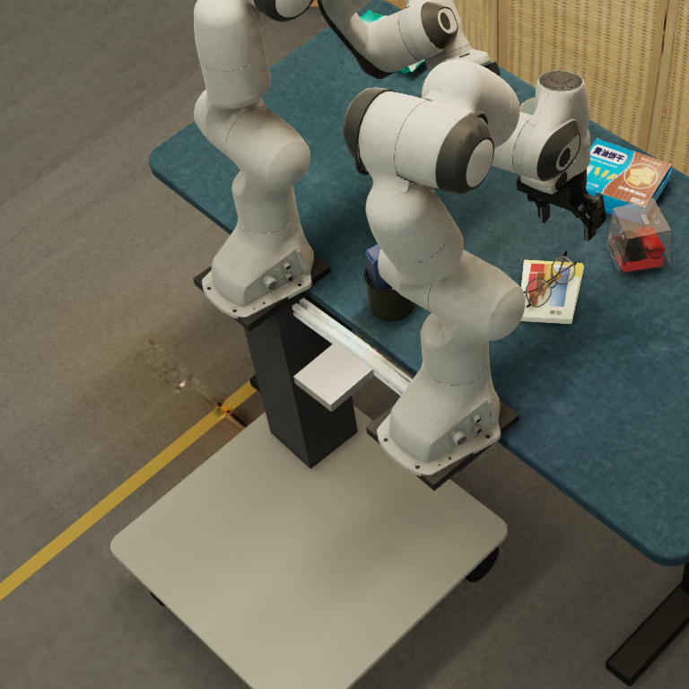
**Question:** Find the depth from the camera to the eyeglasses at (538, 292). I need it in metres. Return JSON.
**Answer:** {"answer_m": 2.56}

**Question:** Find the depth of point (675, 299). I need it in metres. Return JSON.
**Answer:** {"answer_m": 2.55}

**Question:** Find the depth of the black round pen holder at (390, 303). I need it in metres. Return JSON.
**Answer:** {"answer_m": 2.55}

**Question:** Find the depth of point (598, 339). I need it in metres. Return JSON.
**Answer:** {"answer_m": 2.51}

